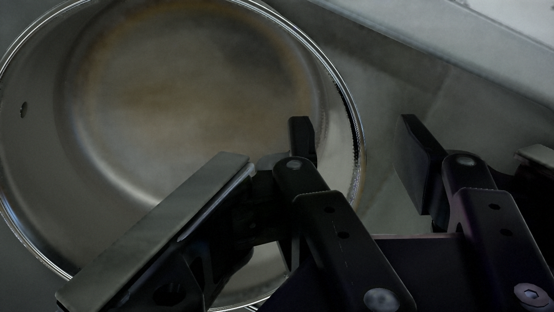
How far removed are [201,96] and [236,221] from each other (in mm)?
97

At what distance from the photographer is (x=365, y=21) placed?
121 mm

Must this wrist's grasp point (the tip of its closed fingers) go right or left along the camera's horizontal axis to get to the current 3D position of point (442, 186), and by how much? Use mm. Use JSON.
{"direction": "right", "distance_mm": 19}

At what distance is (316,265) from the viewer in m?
0.091

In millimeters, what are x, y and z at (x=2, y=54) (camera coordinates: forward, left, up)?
(190, 118, 44)

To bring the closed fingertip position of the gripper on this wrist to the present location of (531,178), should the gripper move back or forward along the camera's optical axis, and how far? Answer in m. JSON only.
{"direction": "back", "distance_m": 0.054}

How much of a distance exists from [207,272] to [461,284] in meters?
0.057

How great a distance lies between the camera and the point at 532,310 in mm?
71

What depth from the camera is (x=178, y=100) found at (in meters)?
0.202

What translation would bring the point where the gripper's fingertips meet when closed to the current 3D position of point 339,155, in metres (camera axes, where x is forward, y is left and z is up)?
(0.007, 0.004, -0.008)

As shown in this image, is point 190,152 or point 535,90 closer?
point 535,90

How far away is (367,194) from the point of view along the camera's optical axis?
0.764 ft

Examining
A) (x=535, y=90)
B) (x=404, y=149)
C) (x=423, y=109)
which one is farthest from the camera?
(x=423, y=109)

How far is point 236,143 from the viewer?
21.4cm

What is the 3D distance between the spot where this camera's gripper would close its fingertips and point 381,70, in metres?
0.047

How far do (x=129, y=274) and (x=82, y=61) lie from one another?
0.137m

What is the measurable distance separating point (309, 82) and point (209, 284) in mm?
116

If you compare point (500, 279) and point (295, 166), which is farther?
point (295, 166)

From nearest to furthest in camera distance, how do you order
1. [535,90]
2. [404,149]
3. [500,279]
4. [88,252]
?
[500,279] → [535,90] → [404,149] → [88,252]

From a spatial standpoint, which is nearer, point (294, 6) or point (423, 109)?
point (294, 6)

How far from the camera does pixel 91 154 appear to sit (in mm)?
209

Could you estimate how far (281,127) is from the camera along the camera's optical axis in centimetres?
21.2

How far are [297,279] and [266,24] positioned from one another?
128mm

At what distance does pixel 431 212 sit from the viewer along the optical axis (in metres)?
0.136

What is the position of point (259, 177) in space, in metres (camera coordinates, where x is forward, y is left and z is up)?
(0.130, 0.005, -0.006)

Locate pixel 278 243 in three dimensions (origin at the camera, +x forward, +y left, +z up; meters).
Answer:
(0.129, -0.001, -0.025)
